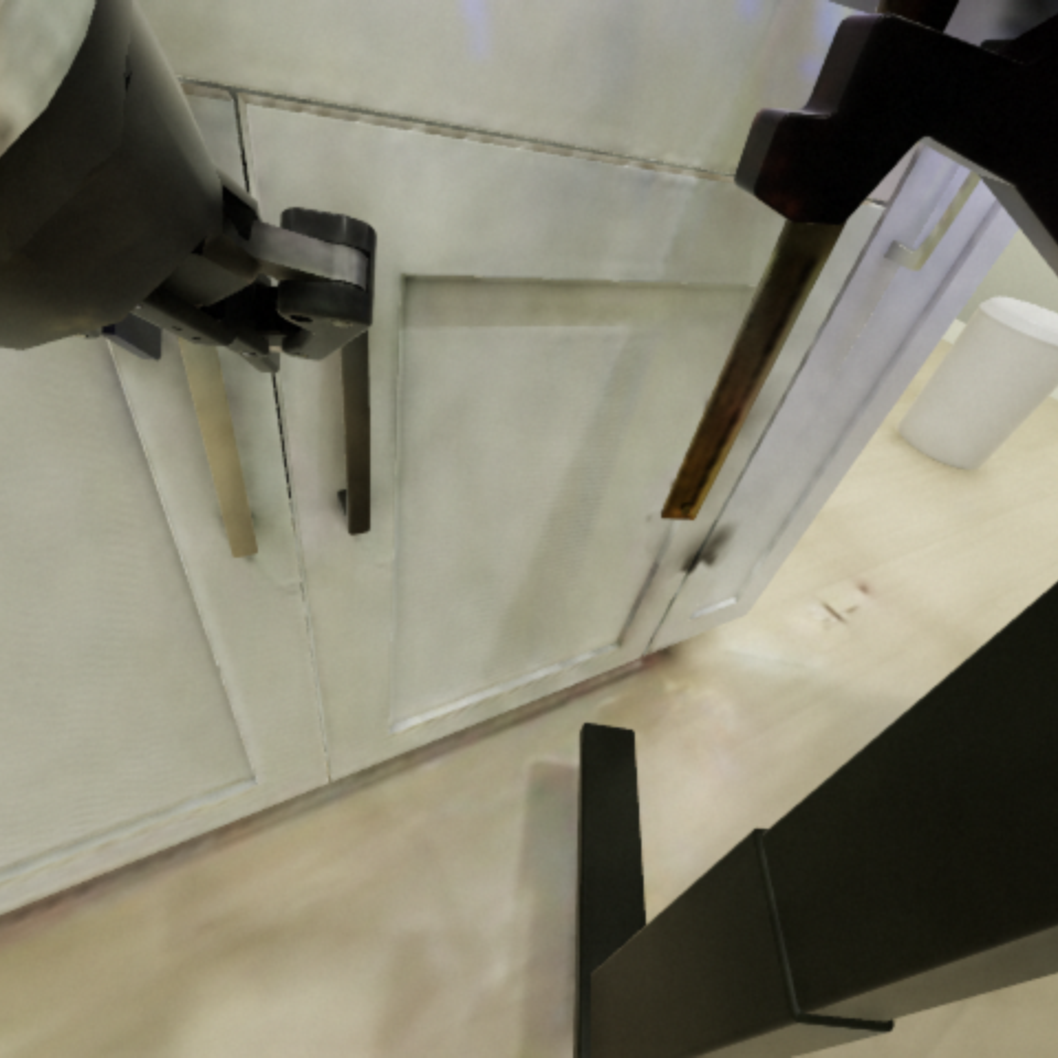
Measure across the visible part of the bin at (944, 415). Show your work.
Real size ≈ 29.3 cm
Edges: (952, 346), (1030, 416)
Apparent size = √((1030 − 952)² + (416 − 346)²) = 105 px
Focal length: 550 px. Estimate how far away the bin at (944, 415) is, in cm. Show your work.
Depth = focal length × real size / apparent size = 550 × 29.3 / 105 = 153.5 cm
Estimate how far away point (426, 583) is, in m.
0.451
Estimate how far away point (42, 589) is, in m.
0.295
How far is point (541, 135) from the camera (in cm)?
25.8
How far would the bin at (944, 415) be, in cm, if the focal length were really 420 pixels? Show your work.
Depth = focal length × real size / apparent size = 420 × 29.3 / 105 = 117.2 cm
